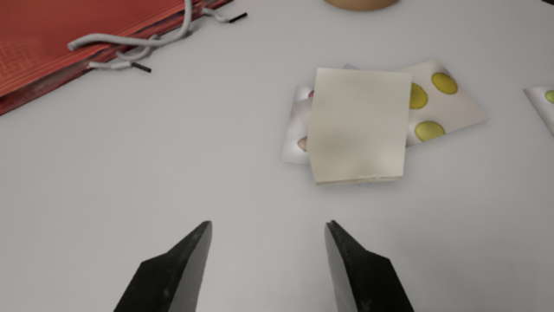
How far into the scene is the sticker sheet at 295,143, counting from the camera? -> about 28 centimeters
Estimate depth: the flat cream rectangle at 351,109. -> about 28 centimeters
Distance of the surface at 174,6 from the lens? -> about 37 centimeters
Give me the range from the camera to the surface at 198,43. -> about 36 centimeters
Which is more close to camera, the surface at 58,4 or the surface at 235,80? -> the surface at 235,80
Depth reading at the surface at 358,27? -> about 36 centimeters
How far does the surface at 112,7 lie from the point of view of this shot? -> about 37 centimeters
